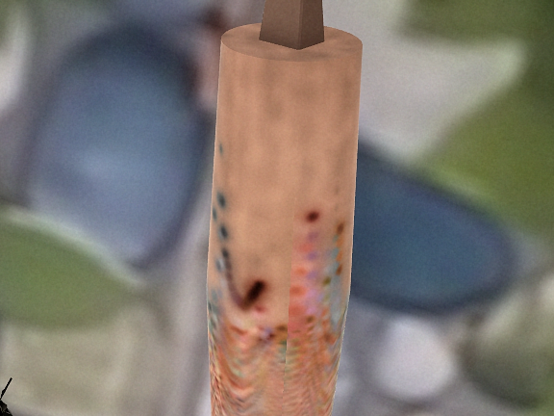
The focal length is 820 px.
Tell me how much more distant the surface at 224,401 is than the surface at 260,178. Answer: Depth difference is 0.9 in.
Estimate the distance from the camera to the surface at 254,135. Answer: Close to 4.9 in.
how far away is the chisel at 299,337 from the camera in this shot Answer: 5.4 in, roughly.
